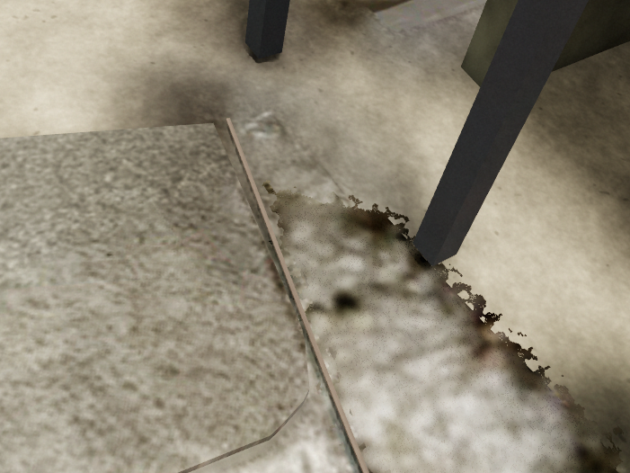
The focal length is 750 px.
**Question:** camera to the surface at (368, 364) distance pls
(A) 936 millimetres (B) 457 millimetres
**Answer:** (A)

**Question:** camera to the surface at (428, 218) distance pls
(A) 388 millimetres (B) 975 millimetres (C) 615 millimetres
**Answer:** (B)

**Question:** What's the distance to the surface at (443, 293) from the camera position?
(A) 2167 millimetres (B) 3158 millimetres (C) 1487 millimetres (D) 1021 millimetres
**Answer:** (D)

**Question:** Is it the case that the surface at (10, 468) lies farther from the camera than the surface at (449, 247)?
(A) Yes (B) No
**Answer:** (B)

**Question:** Determine the distance from the surface at (443, 293) to the surface at (428, 218).
(A) 56 millimetres (B) 27 millimetres (C) 115 millimetres
**Answer:** (C)

**Question:** How far is the surface at (398, 349) away from the surface at (449, 247)?
(A) 153 millimetres (B) 254 millimetres
**Answer:** (A)

**Question:** How far from the surface at (368, 364) is the surface at (465, 455)?
(A) 104 millimetres (B) 159 millimetres (C) 69 millimetres
**Answer:** (B)

